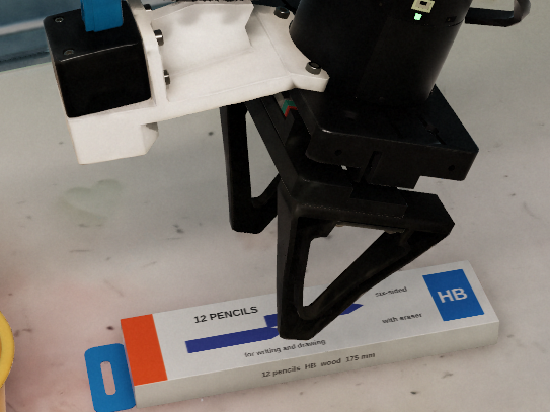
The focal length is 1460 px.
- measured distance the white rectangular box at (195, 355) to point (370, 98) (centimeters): 23
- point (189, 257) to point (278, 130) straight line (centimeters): 28
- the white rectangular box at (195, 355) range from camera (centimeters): 71
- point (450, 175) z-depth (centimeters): 52
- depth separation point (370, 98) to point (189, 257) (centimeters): 27
